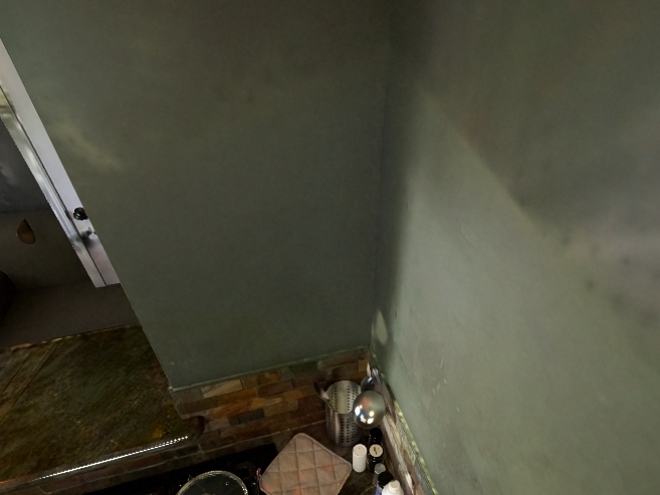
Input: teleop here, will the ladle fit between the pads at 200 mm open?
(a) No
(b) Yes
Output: (b) Yes
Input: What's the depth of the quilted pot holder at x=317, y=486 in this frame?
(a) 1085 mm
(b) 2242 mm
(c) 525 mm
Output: (a) 1085 mm
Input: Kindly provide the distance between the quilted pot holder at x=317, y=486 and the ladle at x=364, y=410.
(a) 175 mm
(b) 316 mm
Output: (b) 316 mm
